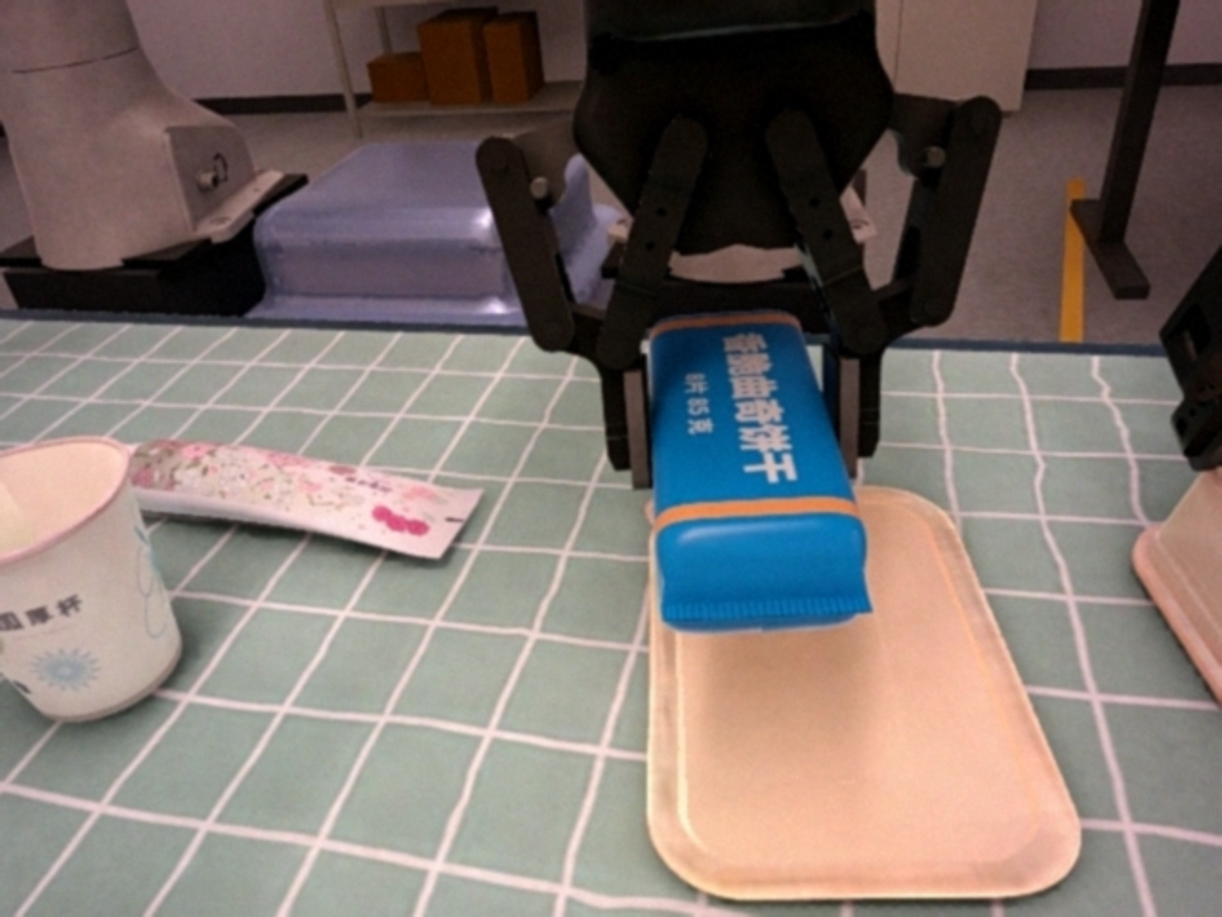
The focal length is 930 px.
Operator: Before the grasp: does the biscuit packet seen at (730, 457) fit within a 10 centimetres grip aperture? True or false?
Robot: true
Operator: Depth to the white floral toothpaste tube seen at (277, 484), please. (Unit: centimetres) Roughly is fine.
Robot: 41
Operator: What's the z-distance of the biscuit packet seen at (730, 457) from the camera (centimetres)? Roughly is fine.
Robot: 25
